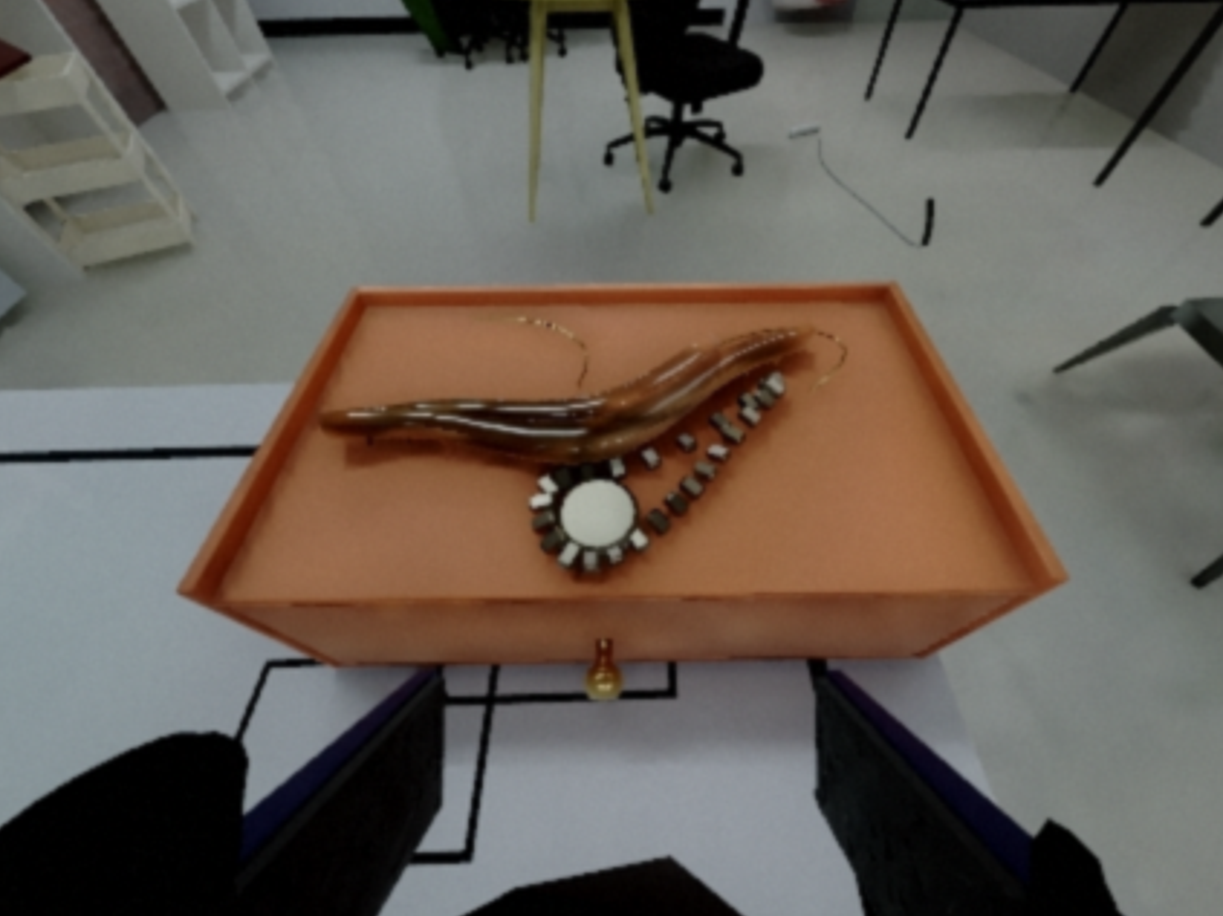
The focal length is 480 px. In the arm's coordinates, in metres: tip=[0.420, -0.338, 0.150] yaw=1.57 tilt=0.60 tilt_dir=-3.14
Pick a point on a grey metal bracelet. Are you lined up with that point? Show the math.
Grey metal bracelet: pixel (582, 524)
Going straight down, the gripper lands at: (633, 772)
Offset right in the image ≈ -0.015 m
Offset up in the image ≈ 0.057 m
Image right, in the arm's axes = (cos(yaw), sin(yaw)) = (cos(1.57), sin(1.57)) = (0.001, 1.000)
Image up, in the arm's axes = (-sin(yaw), cos(yaw)) = (-1.000, 0.001)
Move = offset right * image right + offset up * image up = -0.015 * (0.001, 1.000) + 0.057 * (-1.000, 0.001) = (-0.057, -0.015) m
Goal = tip + move = (0.420, -0.338) + (-0.057, -0.015) = (0.363, -0.353) m
Length of the move = sqrt((-0.057)^2 + (-0.015)^2) = 0.059 m
Lined up (within 0.02 m)? 0.059 >= 0.02, so no
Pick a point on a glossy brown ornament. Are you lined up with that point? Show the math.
Glossy brown ornament: pixel (611, 411)
Going straight down, the gripper lands at: (633, 772)
Offset right in the image ≈ -0.007 m
Offset up in the image ≈ 0.092 m
Image right, in the arm's axes = (cos(yaw), sin(yaw)) = (cos(1.57), sin(1.57)) = (0.001, 1.000)
Image up, in the arm's axes = (-sin(yaw), cos(yaw)) = (-1.000, 0.001)
Move = offset right * image right + offset up * image up = -0.007 * (0.001, 1.000) + 0.092 * (-1.000, 0.001) = (-0.092, -0.007) m
Goal = tip + move = (0.420, -0.338) + (-0.092, -0.007) = (0.328, -0.345) m
Length of the move = sqrt((-0.092)^2 + (-0.007)^2) = 0.092 m
Lined up (within 0.02 m)? 0.092 >= 0.02, so no
